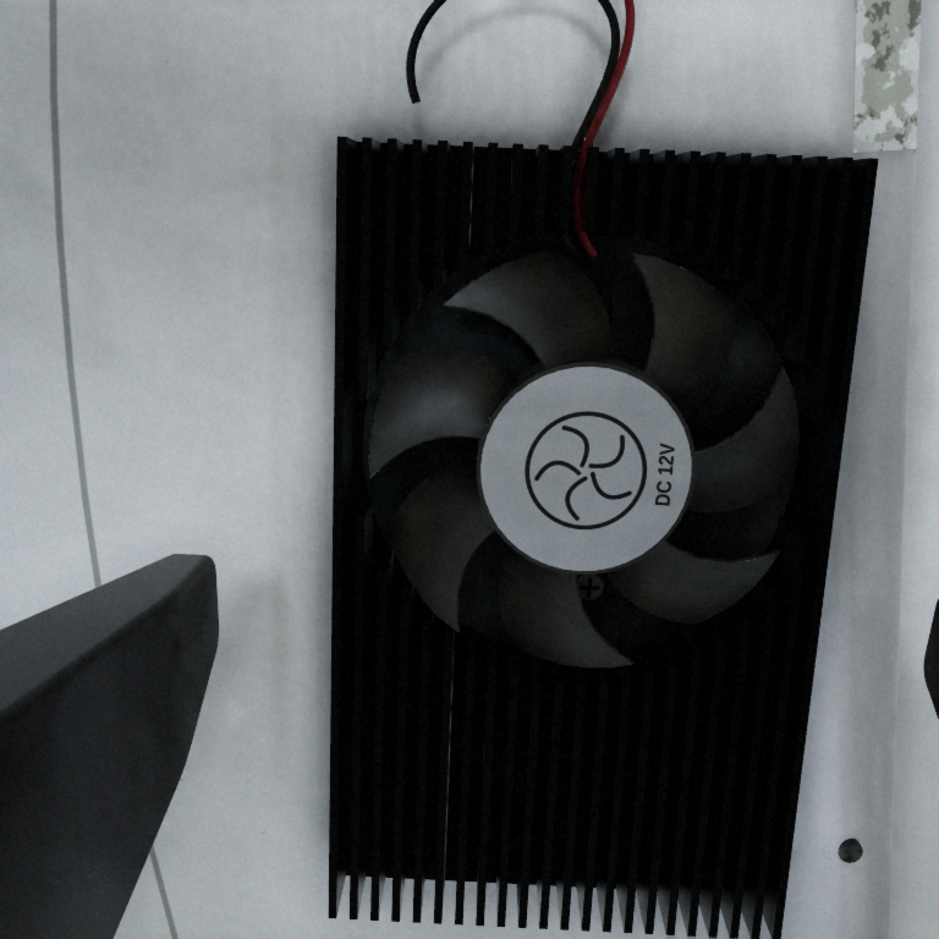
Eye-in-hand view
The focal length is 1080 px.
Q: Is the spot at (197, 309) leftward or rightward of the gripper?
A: Should be left.
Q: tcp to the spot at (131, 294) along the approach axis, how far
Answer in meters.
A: Estimated 0.026 meters.
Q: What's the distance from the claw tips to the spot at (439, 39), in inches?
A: The gap is 2.6 inches.
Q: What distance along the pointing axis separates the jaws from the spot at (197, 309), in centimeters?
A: 2.6 centimeters more.
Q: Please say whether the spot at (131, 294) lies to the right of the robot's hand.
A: Nope
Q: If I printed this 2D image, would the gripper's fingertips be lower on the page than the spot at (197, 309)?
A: Yep.
